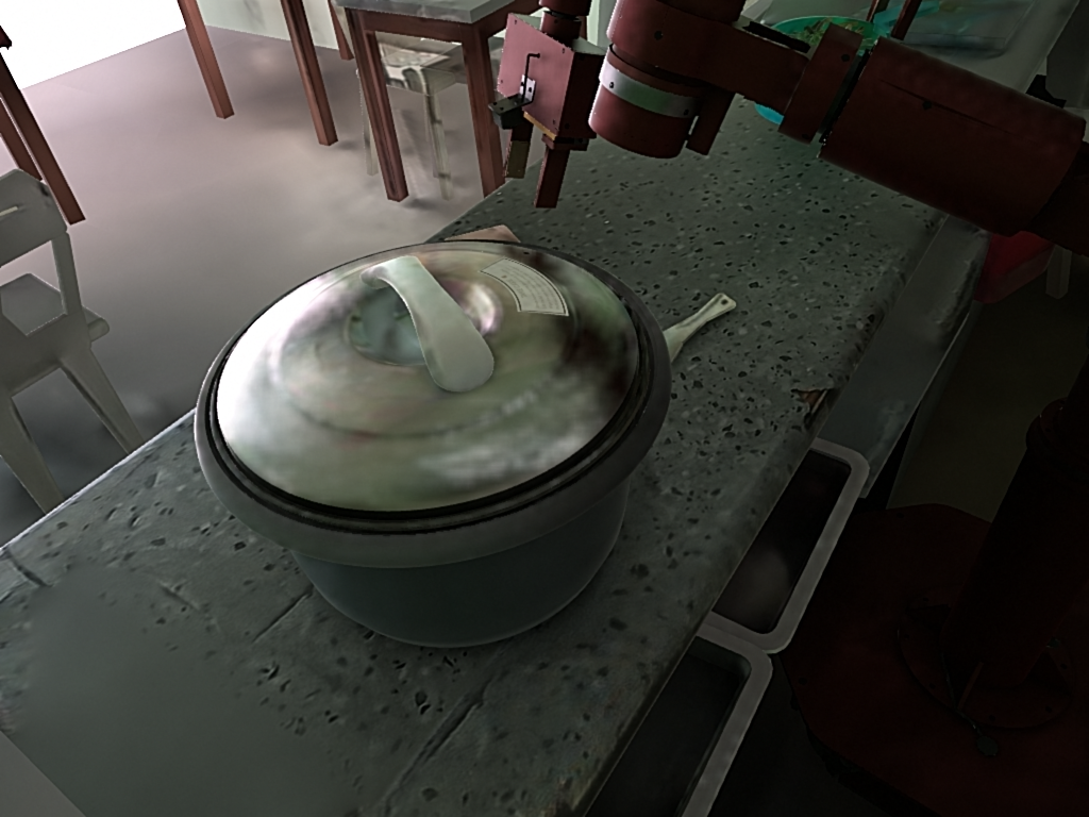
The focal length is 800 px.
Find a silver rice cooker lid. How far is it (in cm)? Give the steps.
Location: (325, 429)
Endpoints: (211, 428), (646, 341)
Apparent size = √((646 - 211)² + (428 - 341)²) = 444 px
True size ≈ 27.5 cm
Distance = focal length × true size / apparent size = 800 × 27.5 / 444 = 49.5 cm
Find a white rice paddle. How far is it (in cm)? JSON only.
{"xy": [715, 306], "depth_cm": 81.6}
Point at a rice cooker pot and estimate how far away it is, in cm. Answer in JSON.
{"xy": [545, 545], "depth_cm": 48.6}
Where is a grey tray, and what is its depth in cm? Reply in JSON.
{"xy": [833, 531], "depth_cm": 99.0}
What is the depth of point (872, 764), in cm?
116.1
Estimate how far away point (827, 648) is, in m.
1.302
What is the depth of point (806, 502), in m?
1.057
